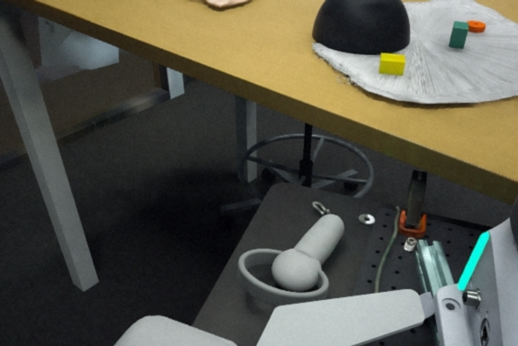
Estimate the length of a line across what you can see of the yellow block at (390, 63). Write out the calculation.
Physical size ≈ 3.6 cm
Endpoints: (379, 63), (404, 65)
Apparent size = sqrt((404 - 379)^2 + (65 - 63)^2) = 25 px
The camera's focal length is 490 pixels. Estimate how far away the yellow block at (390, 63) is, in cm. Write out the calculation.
Distance from the camera = focal length * physical size / apparent size = 490 * 3.6 / 25 = 70.6 cm
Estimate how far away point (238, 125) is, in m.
2.079
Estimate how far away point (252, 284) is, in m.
0.442
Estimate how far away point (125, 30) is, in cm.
84.8
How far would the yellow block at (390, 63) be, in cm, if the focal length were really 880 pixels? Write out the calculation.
Distance from the camera = focal length * physical size / apparent size = 880 * 3.6 / 25 = 126.7 cm
